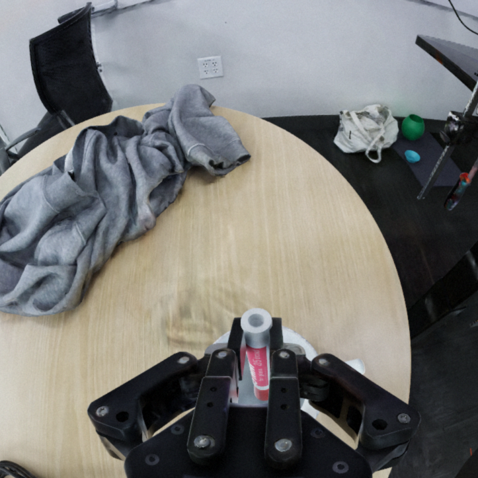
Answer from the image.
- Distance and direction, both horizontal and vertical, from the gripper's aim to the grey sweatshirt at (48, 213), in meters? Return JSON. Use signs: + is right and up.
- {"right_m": -0.264, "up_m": 0.066}
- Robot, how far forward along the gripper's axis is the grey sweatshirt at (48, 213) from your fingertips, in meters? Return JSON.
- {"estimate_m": 0.125}
